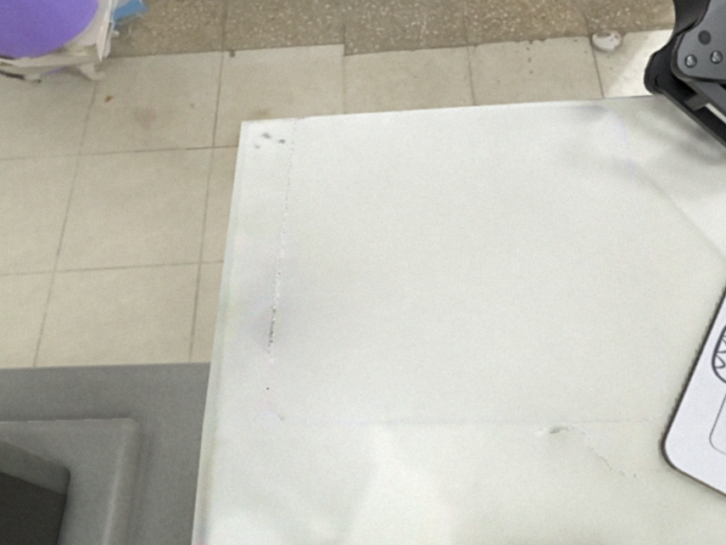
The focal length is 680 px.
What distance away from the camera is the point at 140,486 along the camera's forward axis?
910 mm

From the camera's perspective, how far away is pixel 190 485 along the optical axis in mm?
909

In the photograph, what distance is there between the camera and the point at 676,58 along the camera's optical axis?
0.759ft

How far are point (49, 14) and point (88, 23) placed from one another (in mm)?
102

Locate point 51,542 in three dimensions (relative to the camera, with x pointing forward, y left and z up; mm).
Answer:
(834, 369, -322)

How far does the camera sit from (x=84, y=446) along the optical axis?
0.91 metres

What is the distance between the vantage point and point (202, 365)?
3.280 feet

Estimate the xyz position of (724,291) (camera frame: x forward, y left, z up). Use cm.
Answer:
(24.1, -13.5, -0.7)

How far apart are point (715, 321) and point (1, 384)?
3.317ft

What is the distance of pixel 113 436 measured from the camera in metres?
0.91

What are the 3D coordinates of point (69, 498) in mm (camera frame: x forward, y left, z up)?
(877, 365, -284)

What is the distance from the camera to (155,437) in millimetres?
944

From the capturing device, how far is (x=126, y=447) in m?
0.91

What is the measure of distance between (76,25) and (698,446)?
1.67 m

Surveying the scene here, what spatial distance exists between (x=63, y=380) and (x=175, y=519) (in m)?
0.27

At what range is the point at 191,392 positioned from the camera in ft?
3.18
